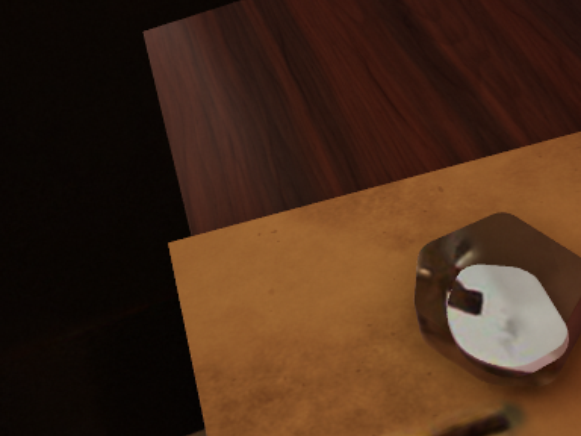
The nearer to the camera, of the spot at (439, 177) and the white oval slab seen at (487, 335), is the white oval slab seen at (487, 335).
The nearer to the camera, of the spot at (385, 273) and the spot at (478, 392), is the spot at (478, 392).
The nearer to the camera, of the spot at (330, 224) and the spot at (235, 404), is the spot at (235, 404).
